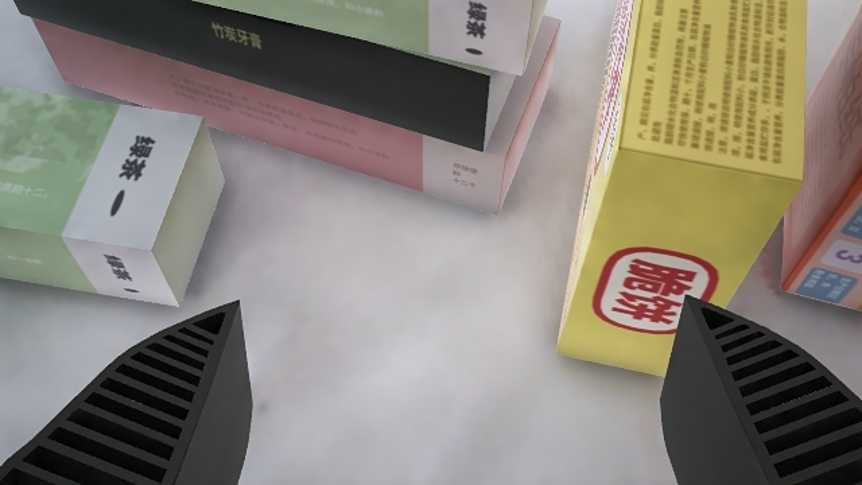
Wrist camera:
Seen from the wrist camera, the green box located at (x=119, y=183) is offset from the fingertips by 11 centimetres to the left.
For the fingertips to be even with the green box located at (x=119, y=183), the arm must advance 13 centimetres.
For the fingers to line up with point (x=827, y=72), the hand should shift 13 centimetres to the right.
Depth-wise, along the approach, the pink box located at (x=485, y=178) lies in front of the fingers by 15 centimetres.
